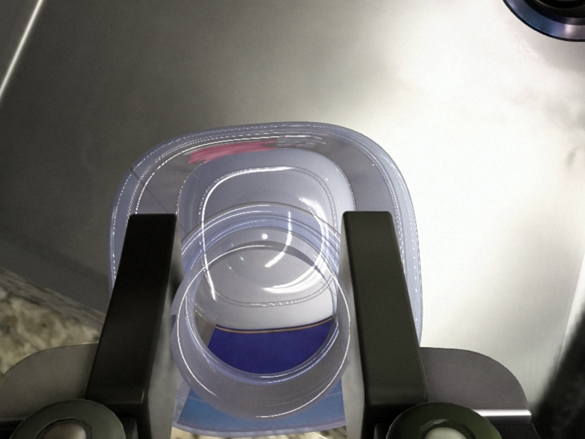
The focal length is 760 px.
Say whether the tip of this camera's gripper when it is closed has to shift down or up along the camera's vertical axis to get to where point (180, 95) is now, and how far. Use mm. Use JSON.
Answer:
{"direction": "up", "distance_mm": 83}

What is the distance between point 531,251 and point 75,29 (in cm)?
31.2

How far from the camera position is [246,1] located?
0.462 m

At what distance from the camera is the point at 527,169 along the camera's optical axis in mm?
473

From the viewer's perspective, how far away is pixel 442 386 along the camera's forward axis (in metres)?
0.088

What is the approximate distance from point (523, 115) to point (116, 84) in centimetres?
25.1

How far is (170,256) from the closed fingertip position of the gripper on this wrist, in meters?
0.020

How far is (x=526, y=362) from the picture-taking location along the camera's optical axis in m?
0.477

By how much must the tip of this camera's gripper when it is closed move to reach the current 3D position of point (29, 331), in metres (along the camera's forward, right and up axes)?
(0.177, -0.100, -0.038)

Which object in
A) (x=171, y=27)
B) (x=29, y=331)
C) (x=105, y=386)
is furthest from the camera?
(x=171, y=27)

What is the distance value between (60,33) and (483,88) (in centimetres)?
26.1

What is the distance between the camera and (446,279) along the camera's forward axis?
47.3 centimetres

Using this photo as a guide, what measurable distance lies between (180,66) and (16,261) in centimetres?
15.1

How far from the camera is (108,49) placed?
46.0 cm

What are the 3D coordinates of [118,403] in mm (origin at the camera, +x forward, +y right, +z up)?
(84, -19, -20)

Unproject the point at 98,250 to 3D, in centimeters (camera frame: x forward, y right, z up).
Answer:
(46.5, -12.0, -1.9)

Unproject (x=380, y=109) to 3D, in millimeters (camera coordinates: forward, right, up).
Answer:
(468, 54, 68)

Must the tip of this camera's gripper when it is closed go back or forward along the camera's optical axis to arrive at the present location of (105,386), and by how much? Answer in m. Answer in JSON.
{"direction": "back", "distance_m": 0.036}

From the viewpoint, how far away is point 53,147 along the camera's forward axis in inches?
18.16

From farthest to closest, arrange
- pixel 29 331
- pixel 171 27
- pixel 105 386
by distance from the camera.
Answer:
pixel 171 27
pixel 29 331
pixel 105 386

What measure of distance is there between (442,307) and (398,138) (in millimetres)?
109

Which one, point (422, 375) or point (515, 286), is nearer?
point (422, 375)

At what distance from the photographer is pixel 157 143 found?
0.464 metres

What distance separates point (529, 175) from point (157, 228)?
402mm

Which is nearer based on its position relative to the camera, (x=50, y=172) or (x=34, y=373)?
(x=34, y=373)

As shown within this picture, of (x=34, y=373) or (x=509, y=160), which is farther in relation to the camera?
(x=509, y=160)

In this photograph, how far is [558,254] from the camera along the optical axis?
1.559 ft
